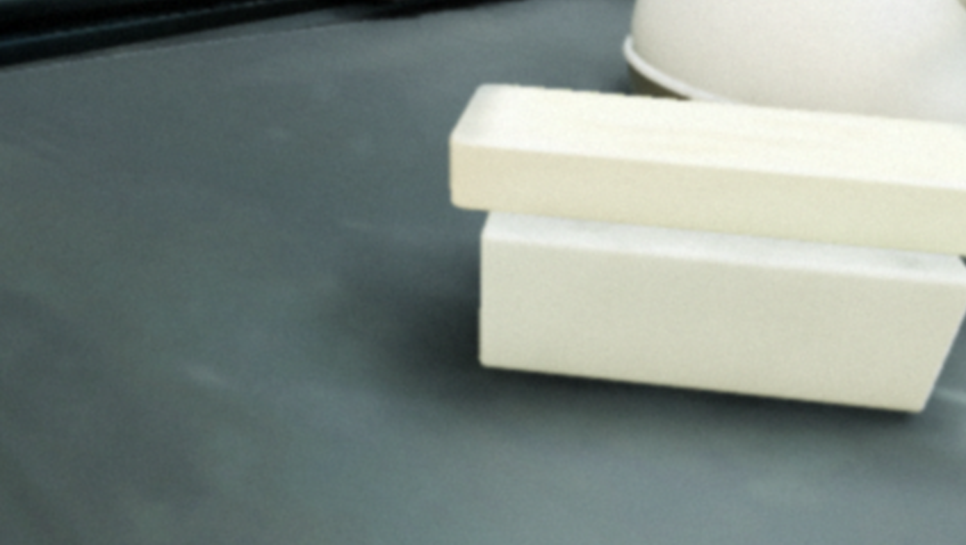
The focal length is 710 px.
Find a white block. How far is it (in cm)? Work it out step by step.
Position in the image: (714, 320)
Endpoints: (481, 290), (954, 335)
Size in the image = √((954 − 481)² + (335 − 290)²) = 475 px
True size ≈ 6.4 cm
Depth = focal length × true size ÷ size in the image = 710 × 6.4 ÷ 475 = 9.6 cm
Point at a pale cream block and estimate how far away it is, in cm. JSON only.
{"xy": [734, 153], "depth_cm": 9.5}
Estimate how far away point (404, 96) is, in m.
0.208
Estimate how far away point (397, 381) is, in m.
0.103
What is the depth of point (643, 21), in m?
0.196
